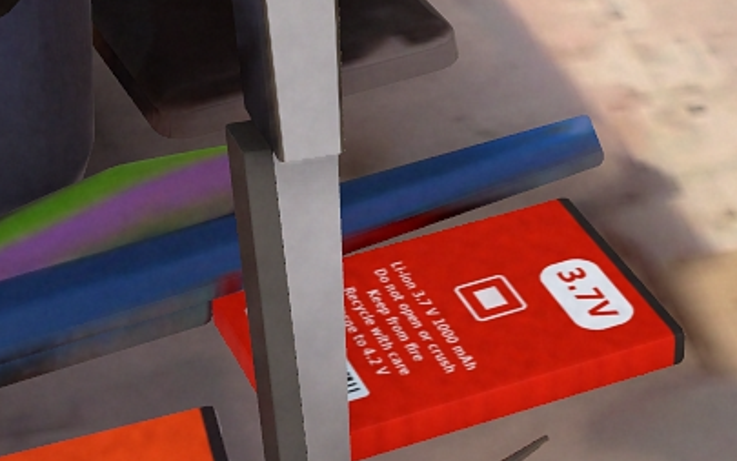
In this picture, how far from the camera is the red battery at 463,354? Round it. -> The depth is 0.29 m.
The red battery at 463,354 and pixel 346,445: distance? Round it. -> Best guess: 0.04 m.
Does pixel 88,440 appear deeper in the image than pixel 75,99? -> No
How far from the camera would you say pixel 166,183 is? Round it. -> It's about 0.31 m away.
